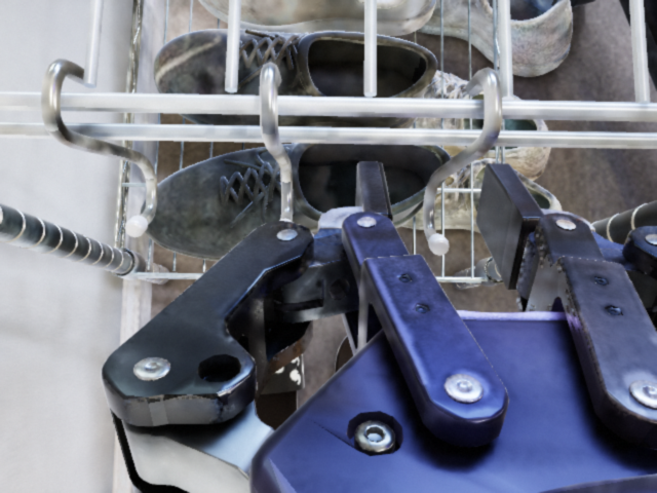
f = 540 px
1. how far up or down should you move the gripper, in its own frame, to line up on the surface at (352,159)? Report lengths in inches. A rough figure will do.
5 down
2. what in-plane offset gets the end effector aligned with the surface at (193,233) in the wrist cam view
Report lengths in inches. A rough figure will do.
6 to the left, 7 down
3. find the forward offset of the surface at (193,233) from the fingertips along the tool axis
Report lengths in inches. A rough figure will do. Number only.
11
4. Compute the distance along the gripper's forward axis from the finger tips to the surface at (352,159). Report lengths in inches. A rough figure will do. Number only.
13
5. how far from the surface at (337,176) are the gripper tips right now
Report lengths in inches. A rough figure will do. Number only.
14
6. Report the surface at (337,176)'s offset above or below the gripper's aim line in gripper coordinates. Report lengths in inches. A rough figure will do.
5 down
